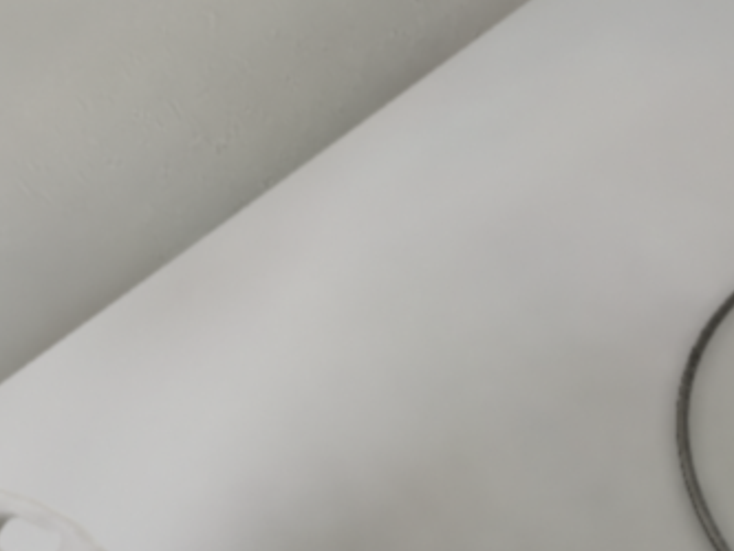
Point (475,161) from point (430,272), distance (cm)? No need to be exact. -> 8
Point (475,161) — depth (cm)? No need to be exact. -> 38
Identify whichever of point (217,42) and point (428,267) lies farther from the camera. -> point (217,42)
Tell me: point (67,197) or point (430,272), which is nearer the camera? -> point (430,272)
